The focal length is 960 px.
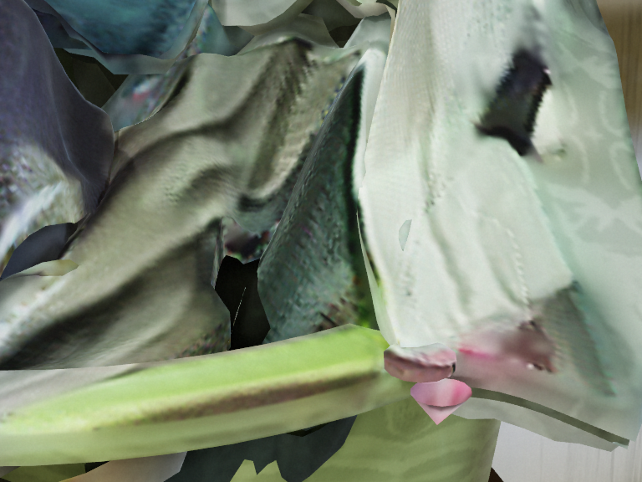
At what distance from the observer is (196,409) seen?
28.9 centimetres

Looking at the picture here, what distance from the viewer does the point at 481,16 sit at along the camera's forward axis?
0.389 meters

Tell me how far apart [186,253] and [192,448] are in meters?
0.083

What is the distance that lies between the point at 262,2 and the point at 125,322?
0.156 meters

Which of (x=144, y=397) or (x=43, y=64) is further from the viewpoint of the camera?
(x=43, y=64)

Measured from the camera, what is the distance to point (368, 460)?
1.207ft

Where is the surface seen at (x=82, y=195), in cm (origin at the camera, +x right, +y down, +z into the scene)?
(-8.2, -1.6, 33.1)

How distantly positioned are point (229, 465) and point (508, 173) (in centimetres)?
14.8

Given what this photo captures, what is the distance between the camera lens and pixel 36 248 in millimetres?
334

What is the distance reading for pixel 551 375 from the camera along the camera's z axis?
0.987ft

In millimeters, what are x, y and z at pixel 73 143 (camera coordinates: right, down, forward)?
(-90, -36, 351)

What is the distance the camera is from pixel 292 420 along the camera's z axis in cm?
29.7

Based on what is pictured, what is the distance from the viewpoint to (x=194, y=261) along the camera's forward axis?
0.350 metres

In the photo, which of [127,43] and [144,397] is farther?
[127,43]

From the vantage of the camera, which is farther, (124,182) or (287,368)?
(124,182)

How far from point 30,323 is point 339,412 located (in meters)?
0.108

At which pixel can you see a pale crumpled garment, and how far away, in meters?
(573, 335), 0.314 meters

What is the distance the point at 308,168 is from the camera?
37.6 centimetres
